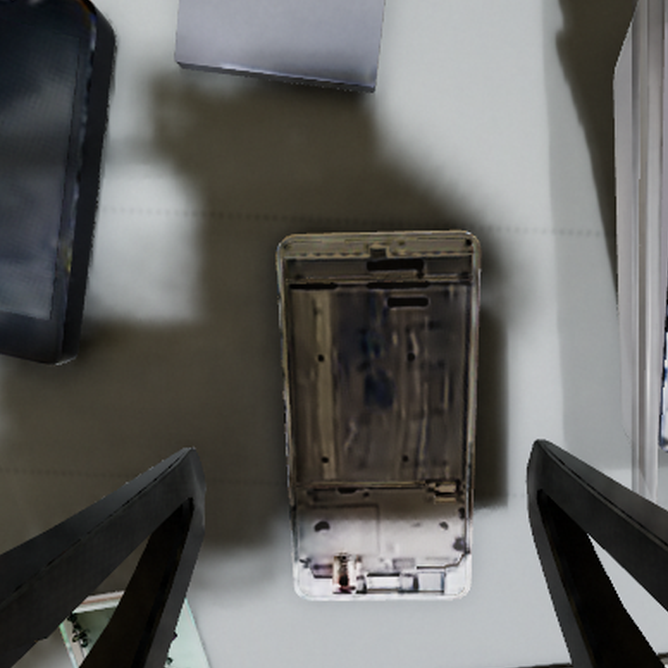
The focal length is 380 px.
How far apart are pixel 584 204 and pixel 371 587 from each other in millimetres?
155

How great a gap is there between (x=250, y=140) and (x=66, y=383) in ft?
0.351

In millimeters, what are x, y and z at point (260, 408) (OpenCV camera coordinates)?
(-24, 28, 141)

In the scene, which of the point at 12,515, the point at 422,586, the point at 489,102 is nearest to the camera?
the point at 489,102

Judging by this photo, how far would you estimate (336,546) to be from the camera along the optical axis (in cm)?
14.1

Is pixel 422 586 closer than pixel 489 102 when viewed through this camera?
No

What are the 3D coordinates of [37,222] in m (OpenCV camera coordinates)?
(-0.088, -0.033, 0.130)

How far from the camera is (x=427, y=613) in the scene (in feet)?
0.473

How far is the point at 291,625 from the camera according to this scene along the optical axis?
152 mm

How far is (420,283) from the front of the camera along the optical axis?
124 millimetres

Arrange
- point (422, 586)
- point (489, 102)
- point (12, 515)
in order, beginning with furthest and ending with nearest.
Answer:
point (12, 515) > point (422, 586) > point (489, 102)

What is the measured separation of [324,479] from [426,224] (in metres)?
0.096

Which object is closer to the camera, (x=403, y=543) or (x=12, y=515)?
(x=403, y=543)

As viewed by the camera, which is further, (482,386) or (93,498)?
(93,498)

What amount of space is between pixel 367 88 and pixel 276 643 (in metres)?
0.206

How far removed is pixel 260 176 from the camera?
0.428 feet

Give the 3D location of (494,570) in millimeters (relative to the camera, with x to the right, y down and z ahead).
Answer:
(64, 93, 138)

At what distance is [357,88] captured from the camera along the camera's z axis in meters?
0.121

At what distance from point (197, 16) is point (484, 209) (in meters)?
0.103

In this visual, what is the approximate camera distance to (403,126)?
122 mm

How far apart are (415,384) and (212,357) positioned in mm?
72

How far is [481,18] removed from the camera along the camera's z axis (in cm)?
11.6

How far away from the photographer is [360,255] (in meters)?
0.124
